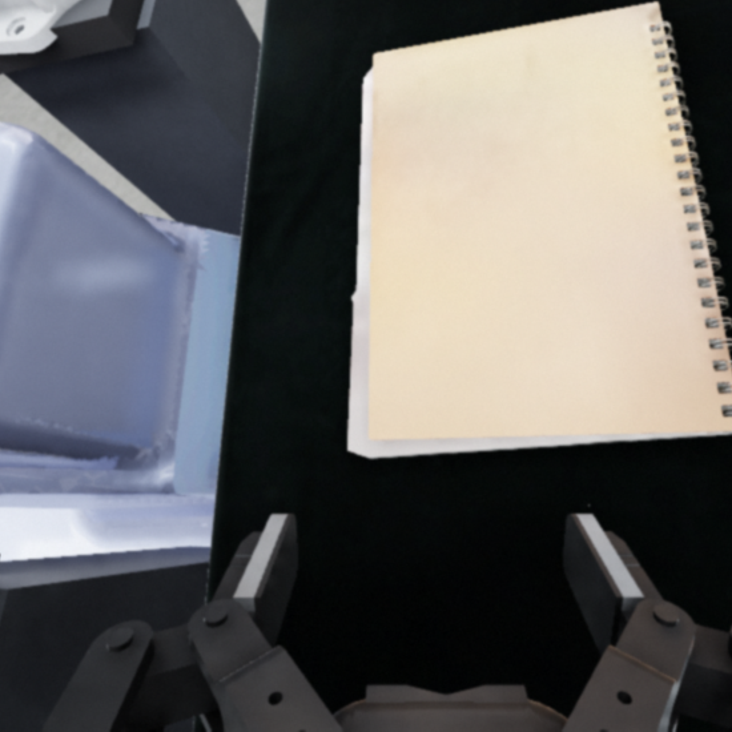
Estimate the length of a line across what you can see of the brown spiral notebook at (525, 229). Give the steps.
True span ≈ 15.1 cm
Edge pixels: (358, 241), (703, 217)
Apparent span = √((703 - 358)² + (241 - 217)²) = 346 px
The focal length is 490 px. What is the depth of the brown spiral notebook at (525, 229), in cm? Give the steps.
Depth = focal length · true span / apparent span = 490 · 15.1 / 346 = 21.4 cm
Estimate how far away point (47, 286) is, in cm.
30.8
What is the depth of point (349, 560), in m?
0.20
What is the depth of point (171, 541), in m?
0.59
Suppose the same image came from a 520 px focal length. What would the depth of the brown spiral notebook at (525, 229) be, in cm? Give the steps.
Depth = focal length · true span / apparent span = 520 · 15.1 / 346 = 22.7 cm
